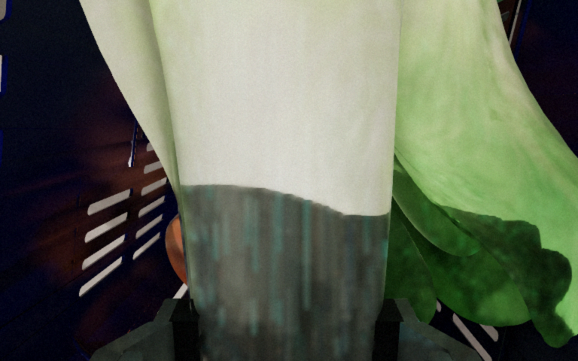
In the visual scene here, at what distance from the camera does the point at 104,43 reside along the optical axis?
0.421 feet

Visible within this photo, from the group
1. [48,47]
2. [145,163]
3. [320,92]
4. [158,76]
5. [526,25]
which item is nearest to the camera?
[320,92]

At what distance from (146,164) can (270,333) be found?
19.6cm

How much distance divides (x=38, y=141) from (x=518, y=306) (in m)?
0.232

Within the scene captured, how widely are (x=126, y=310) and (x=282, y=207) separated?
0.647 feet

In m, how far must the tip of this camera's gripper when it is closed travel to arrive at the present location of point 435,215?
0.079

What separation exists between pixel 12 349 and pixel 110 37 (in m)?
0.141

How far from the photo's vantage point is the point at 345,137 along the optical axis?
0.120 m

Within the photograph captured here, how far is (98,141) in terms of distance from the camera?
0.228m

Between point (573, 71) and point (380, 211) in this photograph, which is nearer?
point (380, 211)

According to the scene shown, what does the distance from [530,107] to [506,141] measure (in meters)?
0.025

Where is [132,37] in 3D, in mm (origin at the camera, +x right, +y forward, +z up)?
(-49, 137, 45)

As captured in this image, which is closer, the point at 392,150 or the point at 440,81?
the point at 392,150

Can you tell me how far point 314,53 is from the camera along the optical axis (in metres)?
0.114

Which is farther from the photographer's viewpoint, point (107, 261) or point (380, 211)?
point (107, 261)

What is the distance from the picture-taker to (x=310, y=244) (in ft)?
0.402

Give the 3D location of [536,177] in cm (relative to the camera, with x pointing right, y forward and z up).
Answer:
(8.7, 15.4, 0.1)

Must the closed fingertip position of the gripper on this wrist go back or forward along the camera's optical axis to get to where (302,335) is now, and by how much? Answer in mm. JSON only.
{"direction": "back", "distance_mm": 34}

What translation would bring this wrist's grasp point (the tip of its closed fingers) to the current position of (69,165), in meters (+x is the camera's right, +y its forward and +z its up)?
(-0.102, 0.045, 0.056)

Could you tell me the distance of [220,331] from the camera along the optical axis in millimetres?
135

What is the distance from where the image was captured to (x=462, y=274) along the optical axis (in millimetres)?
230

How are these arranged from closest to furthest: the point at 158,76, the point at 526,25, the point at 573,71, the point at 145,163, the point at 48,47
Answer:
the point at 158,76
the point at 48,47
the point at 573,71
the point at 526,25
the point at 145,163

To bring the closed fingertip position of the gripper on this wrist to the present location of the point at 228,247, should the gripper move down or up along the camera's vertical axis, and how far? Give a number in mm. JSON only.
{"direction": "up", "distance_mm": 29}

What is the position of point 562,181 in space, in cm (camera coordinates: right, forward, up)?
(9.8, 15.7, 0.0)

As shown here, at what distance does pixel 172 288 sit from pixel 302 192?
9.18 inches

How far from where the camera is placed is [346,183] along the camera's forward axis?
123 mm

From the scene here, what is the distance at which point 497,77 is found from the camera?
17.0 centimetres
